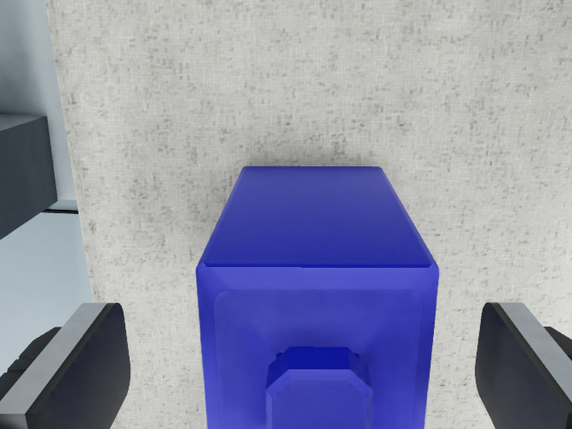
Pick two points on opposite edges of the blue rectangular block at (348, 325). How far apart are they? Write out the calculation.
True size ≈ 4.3 cm
Edge pixels: (199, 325), (434, 325)
Apparent size = 434 - 199 = 235 px
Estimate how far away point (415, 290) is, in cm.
9.5
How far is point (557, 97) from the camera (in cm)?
16.1
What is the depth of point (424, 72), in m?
0.16
